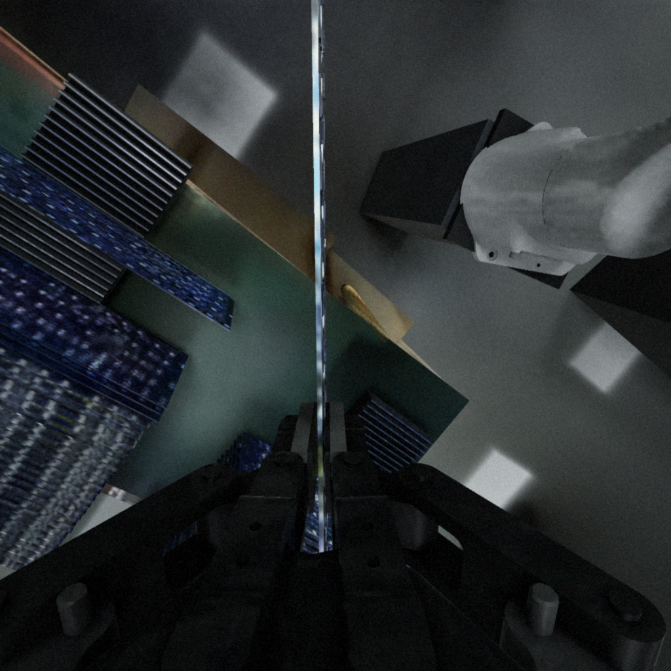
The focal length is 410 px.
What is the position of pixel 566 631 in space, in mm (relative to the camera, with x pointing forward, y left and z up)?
(75, -43, -55)

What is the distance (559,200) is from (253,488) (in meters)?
0.40

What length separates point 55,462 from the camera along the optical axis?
402mm

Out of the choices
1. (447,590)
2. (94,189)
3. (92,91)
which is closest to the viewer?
(447,590)

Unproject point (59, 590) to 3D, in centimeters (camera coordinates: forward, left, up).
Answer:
(7.6, 5.1, -4.7)

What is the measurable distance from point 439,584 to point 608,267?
1.25 meters

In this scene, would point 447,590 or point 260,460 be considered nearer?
point 447,590

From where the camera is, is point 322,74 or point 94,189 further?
point 94,189

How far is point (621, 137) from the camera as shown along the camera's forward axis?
0.34 metres

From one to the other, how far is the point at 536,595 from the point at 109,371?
402 millimetres

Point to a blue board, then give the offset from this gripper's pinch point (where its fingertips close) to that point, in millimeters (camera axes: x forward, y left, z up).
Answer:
[129,346], offset (290, 220, 25)

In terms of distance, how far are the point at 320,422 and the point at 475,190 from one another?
18.37 inches

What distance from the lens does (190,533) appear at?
19.57 inches

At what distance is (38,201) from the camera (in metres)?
0.34

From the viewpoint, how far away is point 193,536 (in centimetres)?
11.4

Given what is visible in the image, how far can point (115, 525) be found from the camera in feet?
0.30

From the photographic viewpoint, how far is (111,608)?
0.263 feet

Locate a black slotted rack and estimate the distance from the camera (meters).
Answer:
(115, 147), 0.426 meters

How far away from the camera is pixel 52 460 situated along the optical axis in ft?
1.31
